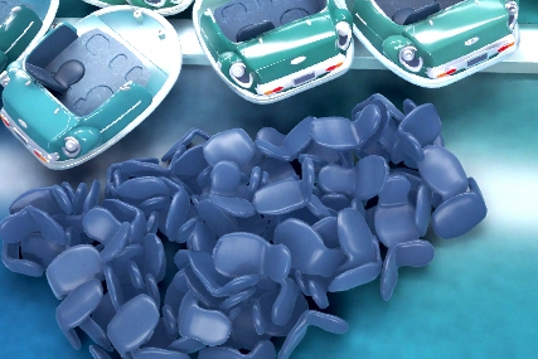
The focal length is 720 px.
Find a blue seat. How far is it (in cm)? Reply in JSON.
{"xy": [440, 174], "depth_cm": 62.2}
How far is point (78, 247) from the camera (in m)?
0.64
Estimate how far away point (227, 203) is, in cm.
62.3
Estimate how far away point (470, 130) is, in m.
0.69
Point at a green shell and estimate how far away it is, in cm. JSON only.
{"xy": [93, 82], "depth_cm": 74.0}
